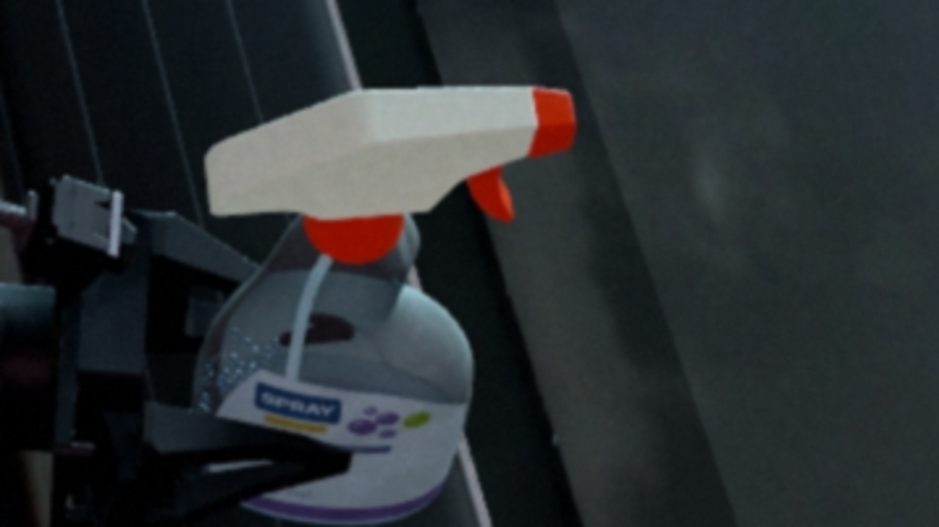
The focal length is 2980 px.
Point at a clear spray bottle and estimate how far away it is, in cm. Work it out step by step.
Position in the image: (300, 360)
Edge pixels: (194, 368), (472, 368)
Apparent span = 472 − 194 = 278 px
Physical span ≈ 9.5 cm
Distance from the camera = focal length × physical span ÷ apparent span = 2980 × 9.5 ÷ 278 = 101.8 cm
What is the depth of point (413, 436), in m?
1.02
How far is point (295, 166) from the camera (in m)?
0.89
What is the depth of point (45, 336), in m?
1.00
